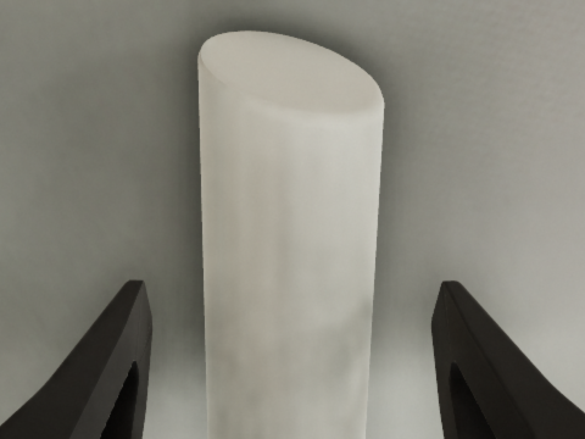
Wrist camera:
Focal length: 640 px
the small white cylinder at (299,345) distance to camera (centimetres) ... 12
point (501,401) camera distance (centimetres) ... 9
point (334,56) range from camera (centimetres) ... 13
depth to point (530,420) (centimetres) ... 9
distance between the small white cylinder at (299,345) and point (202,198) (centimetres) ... 3
